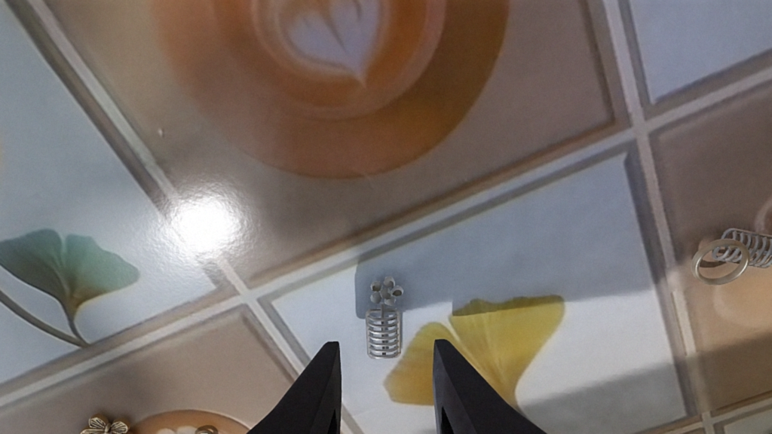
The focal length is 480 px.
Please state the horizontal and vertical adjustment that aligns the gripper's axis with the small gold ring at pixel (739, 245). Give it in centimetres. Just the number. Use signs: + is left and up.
(-8.4, 2.4)

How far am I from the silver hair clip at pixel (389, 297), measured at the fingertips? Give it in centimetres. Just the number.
1.6

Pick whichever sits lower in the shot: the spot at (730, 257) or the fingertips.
the fingertips

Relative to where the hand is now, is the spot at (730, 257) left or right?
right

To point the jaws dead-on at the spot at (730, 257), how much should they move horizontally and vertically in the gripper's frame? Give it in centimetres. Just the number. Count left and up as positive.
(-8.5, 1.9)

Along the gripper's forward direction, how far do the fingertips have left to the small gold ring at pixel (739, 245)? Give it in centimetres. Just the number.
1.1

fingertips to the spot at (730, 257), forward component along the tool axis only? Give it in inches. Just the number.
0.5

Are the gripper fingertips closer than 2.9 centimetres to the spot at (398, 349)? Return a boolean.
true

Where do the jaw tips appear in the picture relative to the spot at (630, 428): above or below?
above

